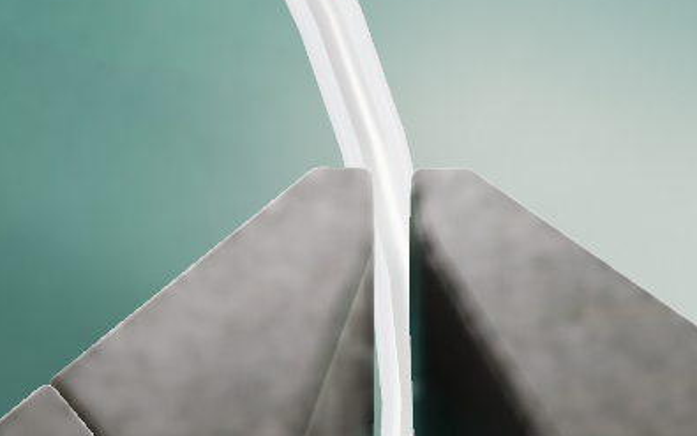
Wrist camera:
Prompt: Find the distance between the point at (290, 244) and the camera. Reply in plain English.
Response: Estimated at 2.3 inches.

Prompt: Checking: how far is the point at (468, 387) from my camera right now? Reply in plain English.
Response: Roughly 2.0 inches.

Prompt: What's the camera depth reading for the point at (224, 336)? Reply in plain English.
Response: 1.9 inches.

Prompt: Which is more close to camera, the point at (323, 214) or the point at (283, 390)? Reply in plain English.
Response: The point at (283, 390) is in front.

Prompt: Estimate the distance between the camera and the point at (186, 332). Reply in plain English.
Response: Somewhere near 1.9 inches.

Prompt: Distance from camera to the point at (422, 311): does it exceed 1 inch? Answer yes or no.
Response: yes

